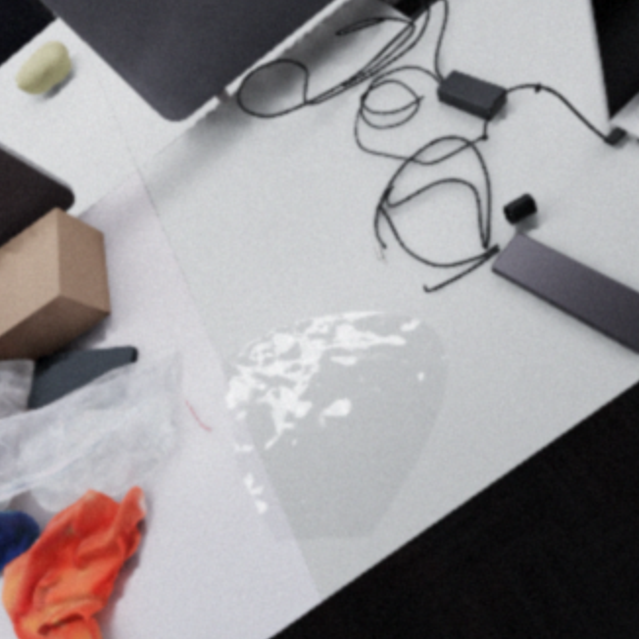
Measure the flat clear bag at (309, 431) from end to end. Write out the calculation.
True size: about 24.2 cm
Endpoints: (233, 442), (438, 413)
Apparent size = sqrt((438 - 233)^2 + (442 - 413)^2) = 207 px
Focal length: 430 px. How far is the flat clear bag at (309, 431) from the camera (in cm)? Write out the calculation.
Distance from the camera = focal length * true size / apparent size = 430 * 24.2 / 207 = 50.3 cm
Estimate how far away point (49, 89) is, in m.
1.014
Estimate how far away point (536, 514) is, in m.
0.986
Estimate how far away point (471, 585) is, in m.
0.979
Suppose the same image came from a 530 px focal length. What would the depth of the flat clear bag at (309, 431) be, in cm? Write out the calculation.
Distance from the camera = focal length * true size / apparent size = 530 * 24.2 / 207 = 62.0 cm
